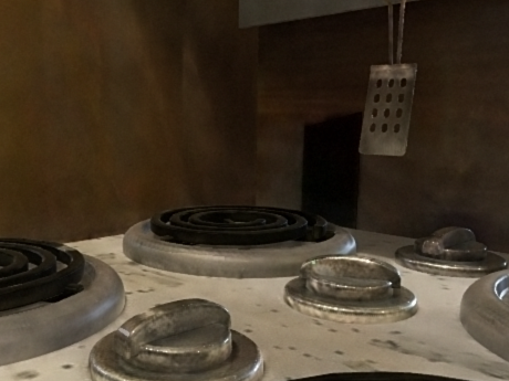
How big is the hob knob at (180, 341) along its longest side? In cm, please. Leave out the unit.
3.5
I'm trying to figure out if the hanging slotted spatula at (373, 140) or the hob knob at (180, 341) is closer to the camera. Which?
hob knob
